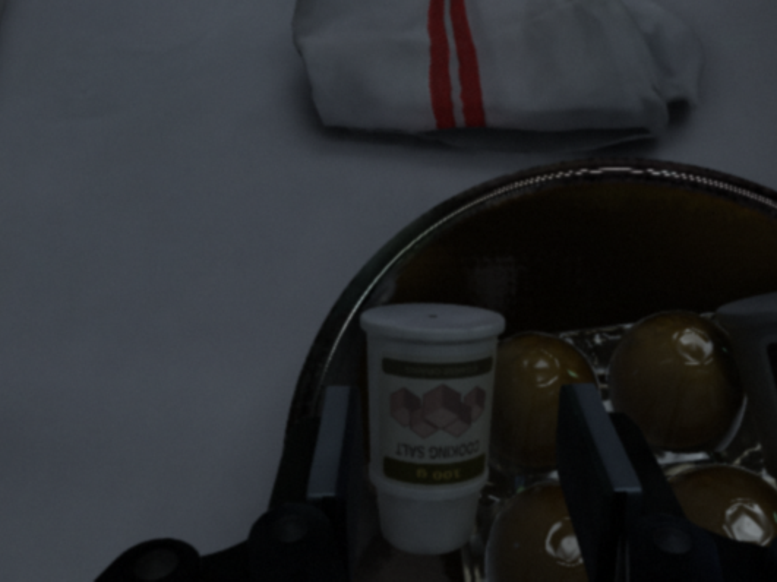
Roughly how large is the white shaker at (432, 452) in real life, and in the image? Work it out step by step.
Actual span ≈ 7.4 cm
Endpoints: (432, 304), (432, 554)
Span in the image = 554 − 304 = 250 px
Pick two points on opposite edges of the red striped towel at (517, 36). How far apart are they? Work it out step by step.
Actual span ≈ 20.6 cm
Endpoints: (294, 15), (705, 55)
Span in the image = √((705 − 294)² + (55 − 15)²) = 413 px
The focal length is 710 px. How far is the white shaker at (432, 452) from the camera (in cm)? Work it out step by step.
Depth = focal length × actual span / span in the image = 710 × 7.4 / 250 = 21.0 cm
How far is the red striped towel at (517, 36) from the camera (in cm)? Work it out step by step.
Depth = focal length × actual span / span in the image = 710 × 20.6 / 413 = 35.4 cm
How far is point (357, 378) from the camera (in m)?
0.229
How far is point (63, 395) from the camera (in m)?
0.306
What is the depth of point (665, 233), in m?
0.255
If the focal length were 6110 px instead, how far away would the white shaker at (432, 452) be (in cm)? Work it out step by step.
Depth = focal length × actual span / span in the image = 6110 × 7.4 / 250 = 180.9 cm
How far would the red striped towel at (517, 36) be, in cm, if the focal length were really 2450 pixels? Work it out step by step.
Depth = focal length × actual span / span in the image = 2450 × 20.6 / 413 = 122.2 cm
